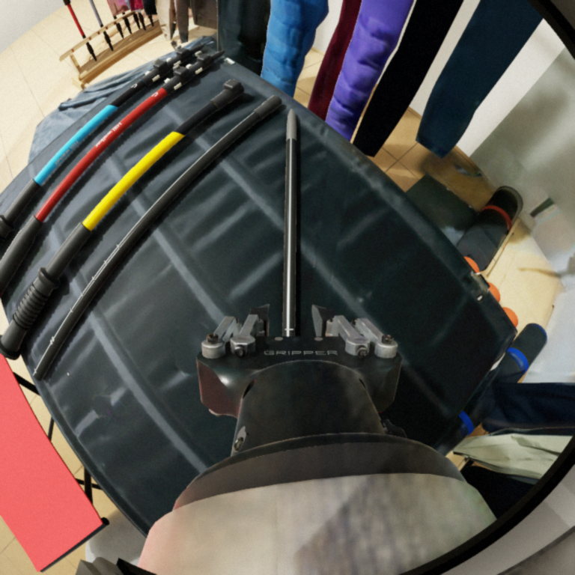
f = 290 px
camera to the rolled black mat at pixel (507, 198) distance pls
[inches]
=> approximately 31.6 inches
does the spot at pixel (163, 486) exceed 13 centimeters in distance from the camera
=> yes
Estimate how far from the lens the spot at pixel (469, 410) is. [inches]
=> approximately 26.3 inches
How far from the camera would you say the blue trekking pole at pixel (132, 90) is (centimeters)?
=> approximately 34.9 centimeters
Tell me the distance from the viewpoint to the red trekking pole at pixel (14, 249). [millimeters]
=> approximately 272 millimeters
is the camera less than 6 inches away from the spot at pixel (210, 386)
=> yes
